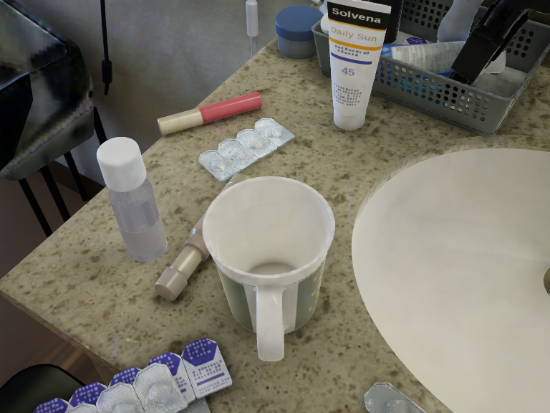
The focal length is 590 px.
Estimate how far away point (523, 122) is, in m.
0.629
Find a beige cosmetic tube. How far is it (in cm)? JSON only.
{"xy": [195, 243], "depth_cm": 50.1}
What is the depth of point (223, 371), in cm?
43.7
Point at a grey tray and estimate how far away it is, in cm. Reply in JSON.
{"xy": [482, 117], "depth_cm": 63.2}
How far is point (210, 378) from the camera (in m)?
0.433
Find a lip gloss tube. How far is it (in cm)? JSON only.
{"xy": [216, 111], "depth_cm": 63.4}
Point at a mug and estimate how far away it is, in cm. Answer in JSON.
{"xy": [296, 228], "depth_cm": 46.7}
